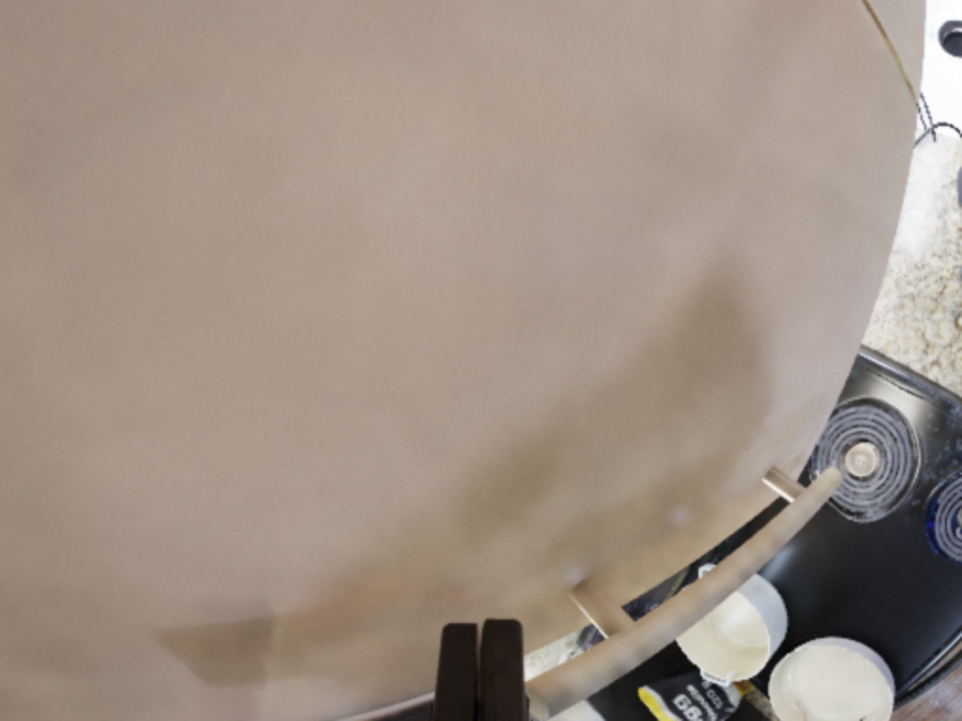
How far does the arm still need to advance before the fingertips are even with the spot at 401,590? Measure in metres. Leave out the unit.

0.008

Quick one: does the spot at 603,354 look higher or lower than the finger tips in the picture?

higher

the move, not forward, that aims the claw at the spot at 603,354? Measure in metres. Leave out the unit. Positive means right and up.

0.023, 0.060

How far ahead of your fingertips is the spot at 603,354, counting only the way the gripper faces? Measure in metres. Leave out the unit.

0.014

